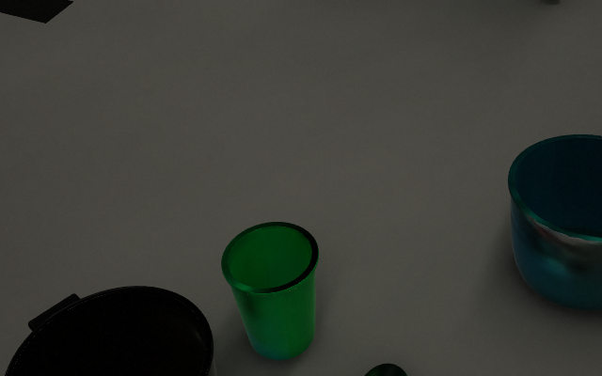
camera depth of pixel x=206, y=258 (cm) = 66.0
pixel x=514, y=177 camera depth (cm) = 58.5
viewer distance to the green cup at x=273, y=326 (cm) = 55.2
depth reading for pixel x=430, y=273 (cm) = 63.2
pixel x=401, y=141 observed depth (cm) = 74.8
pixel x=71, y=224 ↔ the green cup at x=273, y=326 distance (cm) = 23.1
